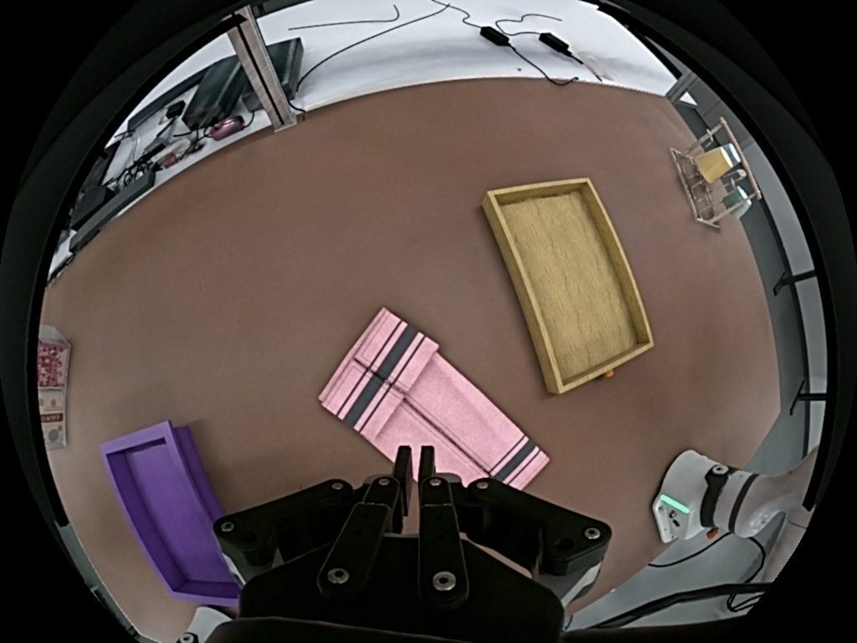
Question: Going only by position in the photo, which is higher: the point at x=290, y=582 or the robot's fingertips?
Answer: the robot's fingertips

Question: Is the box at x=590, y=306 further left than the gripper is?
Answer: no

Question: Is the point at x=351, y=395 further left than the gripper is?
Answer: yes

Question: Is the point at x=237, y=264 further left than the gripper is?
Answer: yes

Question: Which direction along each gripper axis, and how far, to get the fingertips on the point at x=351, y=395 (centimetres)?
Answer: 10 left; 2 down; 23 forward

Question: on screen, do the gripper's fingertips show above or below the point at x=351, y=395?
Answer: below

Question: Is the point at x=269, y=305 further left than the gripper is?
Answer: yes

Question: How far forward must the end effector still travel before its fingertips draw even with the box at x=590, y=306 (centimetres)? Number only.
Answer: 30

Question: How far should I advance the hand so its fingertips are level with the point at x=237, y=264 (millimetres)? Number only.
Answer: 261

